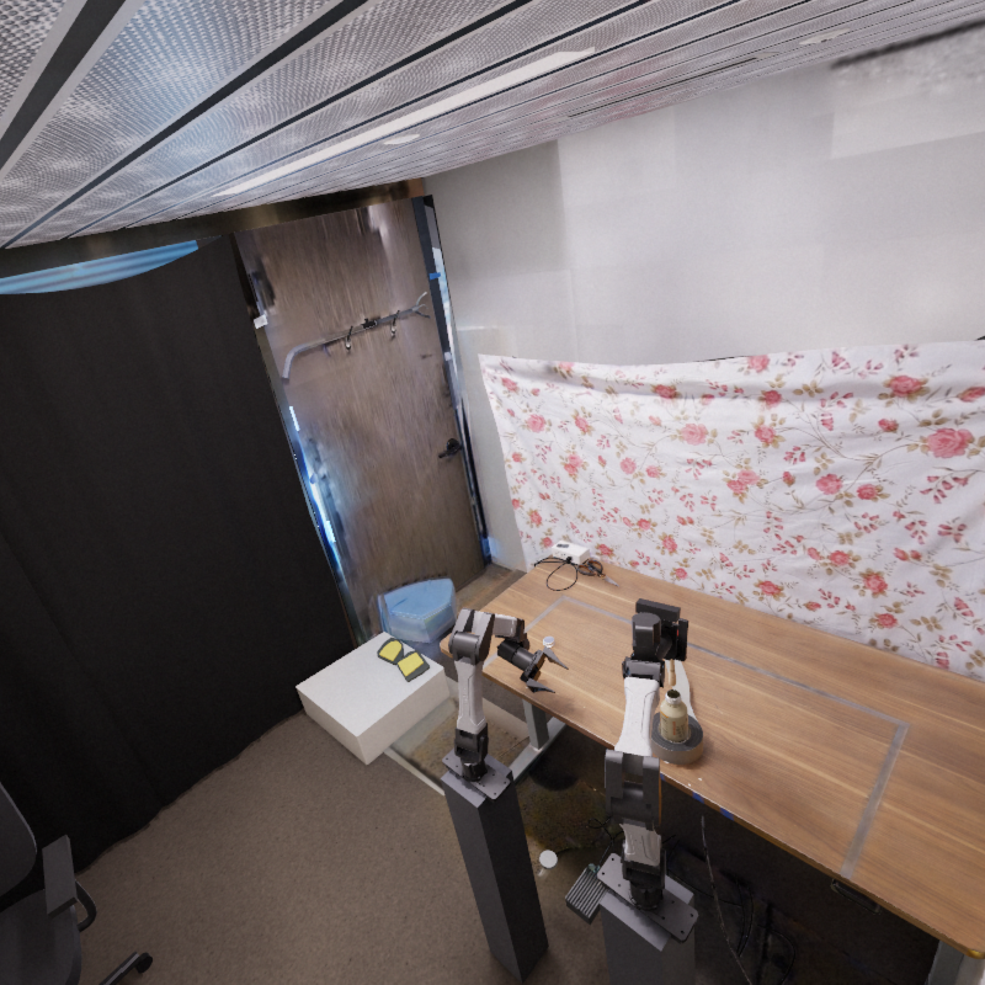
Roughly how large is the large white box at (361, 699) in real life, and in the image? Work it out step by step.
True size ≈ 60.2 cm
Endpoints: (326, 730), (419, 651)
Size in the image = √((419 − 326)² + (730 − 651)²) = 122 px
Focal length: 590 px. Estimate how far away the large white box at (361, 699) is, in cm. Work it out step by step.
Depth = focal length × true size ÷ size in the image = 590 × 60.2 ÷ 122 = 291.1 cm
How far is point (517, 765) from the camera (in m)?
2.568
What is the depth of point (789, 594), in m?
1.862
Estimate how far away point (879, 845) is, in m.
1.249
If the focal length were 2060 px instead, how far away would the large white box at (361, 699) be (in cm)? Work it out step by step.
Depth = focal length × true size ÷ size in the image = 2060 × 60.2 ÷ 122 = 1016.5 cm
